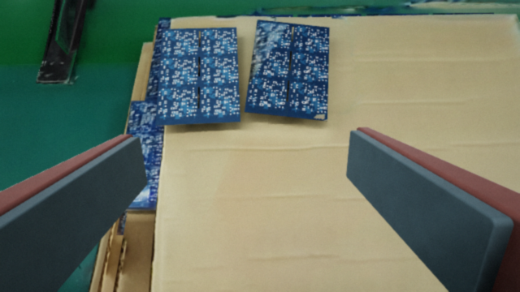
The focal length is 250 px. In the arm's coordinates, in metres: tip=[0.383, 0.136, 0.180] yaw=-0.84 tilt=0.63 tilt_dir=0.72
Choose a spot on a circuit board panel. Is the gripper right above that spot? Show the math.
Circuit board panel: pixel (216, 77)
Where the gripper would land: (249, 196)
Gap right in the image ≈ -0.036 m
Gap up in the image ≈ 0.141 m
Image right, in the arm's axes = (cos(yaw), sin(yaw)) = (cos(-0.84), sin(-0.84)) = (0.667, -0.745)
Image up, in the arm's axes = (-sin(yaw), cos(yaw)) = (0.745, 0.667)
Move = gap right × image right + gap up × image up = -0.036 × (0.667, -0.745) + 0.141 × (0.745, 0.667) = (0.081, 0.121) m
Target = tip + move = (0.383, 0.136) + (0.081, 0.121) = (0.464, 0.257) m
Distance to move = √(0.081² + 0.121²) = 0.146 m
Lined up (within 0.02 m)? 0.146 ≥ 0.02, so no
